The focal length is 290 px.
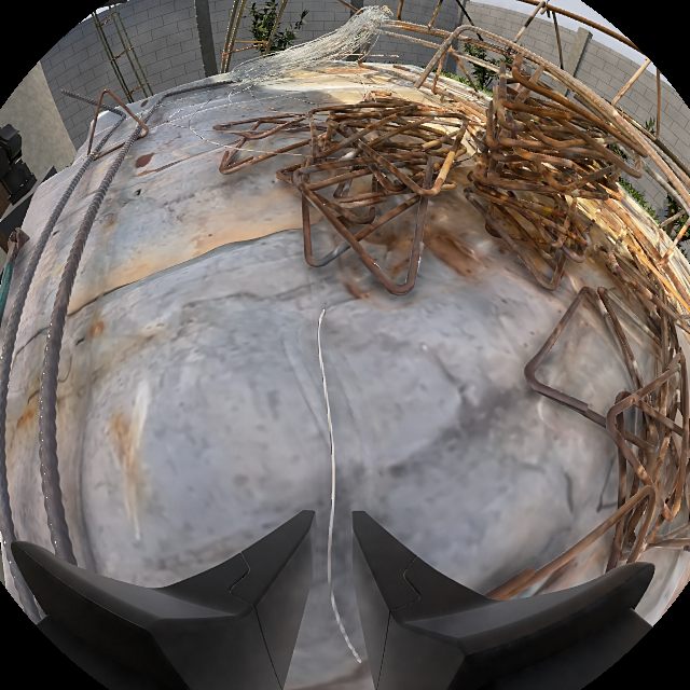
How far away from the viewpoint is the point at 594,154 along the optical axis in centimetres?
11.3

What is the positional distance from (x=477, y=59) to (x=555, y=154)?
32.2cm

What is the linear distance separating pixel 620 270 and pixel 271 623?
0.235 metres

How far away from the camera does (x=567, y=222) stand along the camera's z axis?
0.587ft

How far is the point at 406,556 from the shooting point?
0.047 m

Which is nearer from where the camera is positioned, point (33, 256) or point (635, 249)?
point (33, 256)

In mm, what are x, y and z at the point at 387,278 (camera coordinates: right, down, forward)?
(24, -38, 161)

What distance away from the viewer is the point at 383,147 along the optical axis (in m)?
0.211

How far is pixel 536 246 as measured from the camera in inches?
7.24

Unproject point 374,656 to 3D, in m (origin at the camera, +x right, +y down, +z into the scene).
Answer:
(0.006, 0.064, 0.034)

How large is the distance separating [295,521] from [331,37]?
593 mm

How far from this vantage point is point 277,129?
244 mm

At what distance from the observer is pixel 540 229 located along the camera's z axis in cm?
17.2

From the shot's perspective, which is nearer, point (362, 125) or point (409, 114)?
point (409, 114)

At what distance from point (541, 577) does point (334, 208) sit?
10.17 inches

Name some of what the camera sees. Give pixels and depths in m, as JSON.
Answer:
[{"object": "rusty triangular stirrup", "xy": [369, 265], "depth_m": 0.164}, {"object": "brown rebar", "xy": [60, 316], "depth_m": 0.116}, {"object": "silver tie wire coil", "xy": [320, 44], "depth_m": 0.288}]

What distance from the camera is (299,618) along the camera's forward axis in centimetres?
4.8
